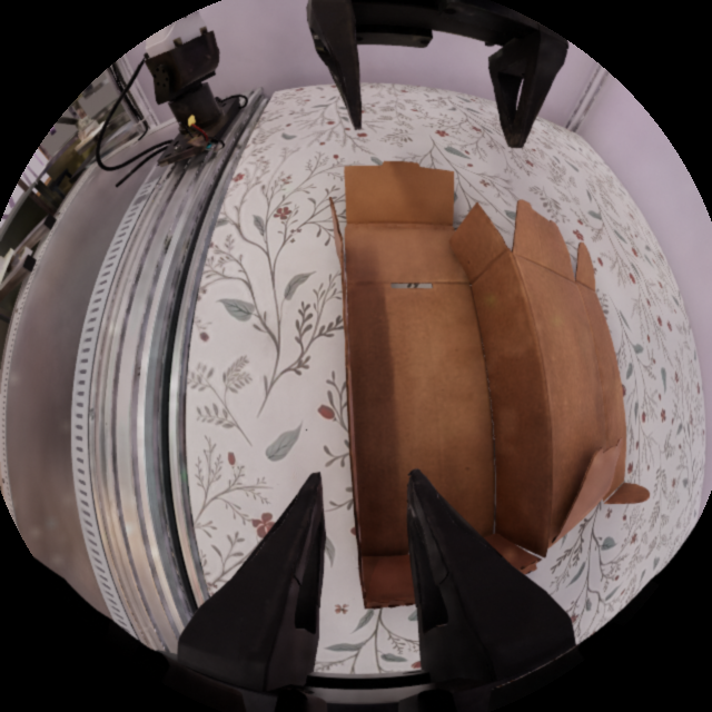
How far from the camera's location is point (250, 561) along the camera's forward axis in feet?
0.14

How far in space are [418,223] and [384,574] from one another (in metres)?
0.24

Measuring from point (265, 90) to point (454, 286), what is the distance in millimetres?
587

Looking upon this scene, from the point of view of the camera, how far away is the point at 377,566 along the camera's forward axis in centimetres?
11.2

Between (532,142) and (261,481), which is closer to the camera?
(261,481)

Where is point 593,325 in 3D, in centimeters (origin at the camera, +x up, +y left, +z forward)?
(2.4, -18.8, 14.7)

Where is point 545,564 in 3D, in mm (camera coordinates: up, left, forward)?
(-164, -149, 120)

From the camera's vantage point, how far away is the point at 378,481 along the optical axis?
0.14 m

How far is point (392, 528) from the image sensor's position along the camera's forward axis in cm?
13.2

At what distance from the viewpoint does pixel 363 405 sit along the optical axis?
5.97 inches

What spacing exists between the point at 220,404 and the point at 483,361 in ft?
0.58

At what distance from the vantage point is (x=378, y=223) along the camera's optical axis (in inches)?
7.30

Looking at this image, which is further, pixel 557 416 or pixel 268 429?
pixel 268 429

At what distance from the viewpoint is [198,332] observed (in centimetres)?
16.9

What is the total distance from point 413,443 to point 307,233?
0.559 feet

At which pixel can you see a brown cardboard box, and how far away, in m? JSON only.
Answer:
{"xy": [517, 293], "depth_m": 0.125}

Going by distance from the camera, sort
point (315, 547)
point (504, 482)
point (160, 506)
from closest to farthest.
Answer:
point (315, 547) < point (504, 482) < point (160, 506)

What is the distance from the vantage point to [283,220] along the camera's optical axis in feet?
0.63
